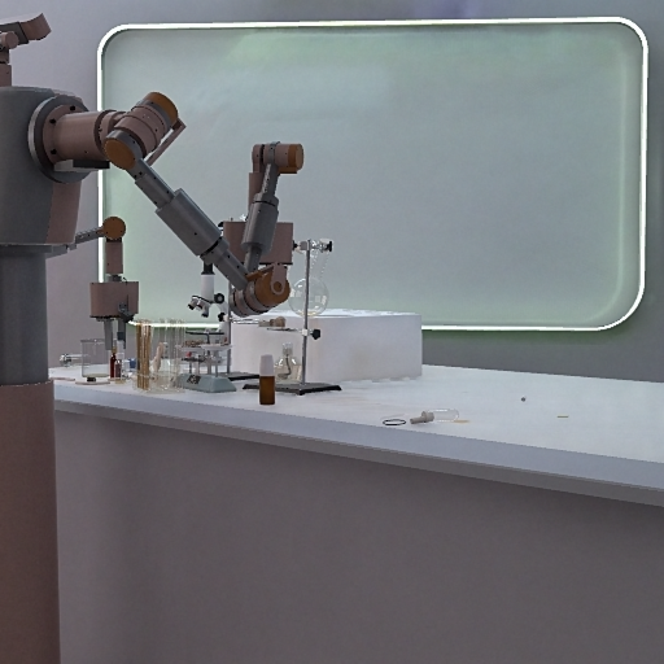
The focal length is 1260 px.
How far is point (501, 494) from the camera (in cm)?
200.4
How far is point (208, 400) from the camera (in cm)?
267.7
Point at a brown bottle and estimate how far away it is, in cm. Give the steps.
Location: (265, 388)
Opposite edges: (267, 376), (267, 405)
Apparent size = 405 - 376 = 29 px
Actual size ≈ 6.1 cm
Distance from the camera = focal length × actual size / apparent size = 1260 × 6.1 / 29 = 265.0 cm
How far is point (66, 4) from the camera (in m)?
4.29
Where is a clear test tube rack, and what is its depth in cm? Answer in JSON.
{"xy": [166, 387], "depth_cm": 278.9}
